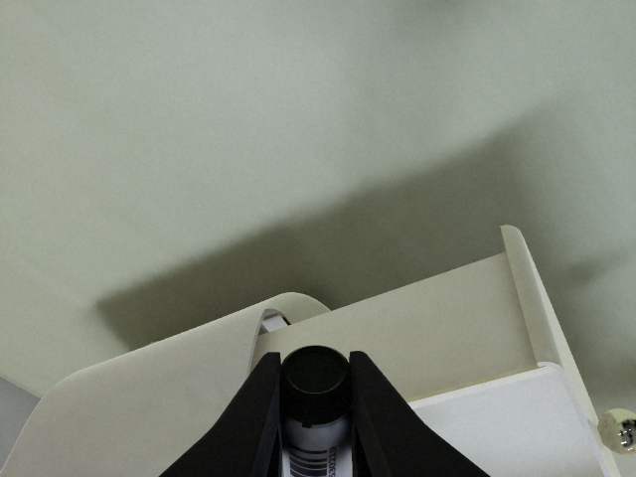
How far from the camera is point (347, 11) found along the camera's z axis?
274mm

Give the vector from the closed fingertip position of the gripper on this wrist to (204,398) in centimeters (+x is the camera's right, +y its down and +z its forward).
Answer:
(-5.4, 4.8, 15.0)

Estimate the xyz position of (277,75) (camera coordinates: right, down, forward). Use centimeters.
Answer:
(-2.1, -8.7, 29.6)

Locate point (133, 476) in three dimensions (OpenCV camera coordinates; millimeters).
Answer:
(-84, 108, 254)

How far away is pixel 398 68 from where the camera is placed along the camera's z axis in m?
0.29

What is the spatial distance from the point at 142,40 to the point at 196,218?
0.11 metres

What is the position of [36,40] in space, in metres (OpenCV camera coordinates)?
(-0.149, -0.105, 0.295)

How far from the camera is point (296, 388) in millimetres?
101

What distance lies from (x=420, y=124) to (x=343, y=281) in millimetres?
124

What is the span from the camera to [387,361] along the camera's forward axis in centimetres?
23.6

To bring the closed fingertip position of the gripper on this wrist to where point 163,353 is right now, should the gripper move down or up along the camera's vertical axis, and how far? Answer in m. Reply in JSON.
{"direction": "down", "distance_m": 0.037}

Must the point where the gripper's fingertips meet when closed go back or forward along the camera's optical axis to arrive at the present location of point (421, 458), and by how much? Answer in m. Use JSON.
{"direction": "back", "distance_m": 0.046}

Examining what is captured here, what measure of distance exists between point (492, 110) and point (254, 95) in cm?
12.8

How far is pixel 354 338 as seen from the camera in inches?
10.12

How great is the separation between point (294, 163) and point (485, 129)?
10.9cm

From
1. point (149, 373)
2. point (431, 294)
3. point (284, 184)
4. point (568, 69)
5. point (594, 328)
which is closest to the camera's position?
point (431, 294)

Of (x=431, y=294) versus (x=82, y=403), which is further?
(x=82, y=403)

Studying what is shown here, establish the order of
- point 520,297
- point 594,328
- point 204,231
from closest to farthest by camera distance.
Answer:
point 520,297 → point 204,231 → point 594,328

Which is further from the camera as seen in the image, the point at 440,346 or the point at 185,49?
the point at 185,49

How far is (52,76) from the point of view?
306 millimetres

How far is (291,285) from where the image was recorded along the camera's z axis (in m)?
0.39

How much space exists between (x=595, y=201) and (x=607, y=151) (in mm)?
33

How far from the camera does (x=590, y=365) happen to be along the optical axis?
409 millimetres

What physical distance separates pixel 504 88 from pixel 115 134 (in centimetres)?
21.9

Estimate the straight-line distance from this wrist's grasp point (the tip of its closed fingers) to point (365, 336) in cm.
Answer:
14.1

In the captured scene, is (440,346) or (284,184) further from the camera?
(284,184)

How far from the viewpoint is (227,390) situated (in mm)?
262
